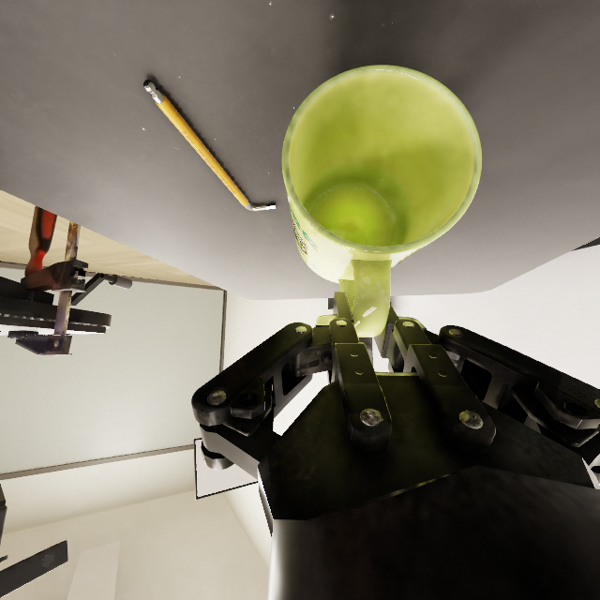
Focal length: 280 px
Prompt: How far must the fingertips go to be at the allen key?
A: 17.4 cm
B: 34.7 cm
Response: A

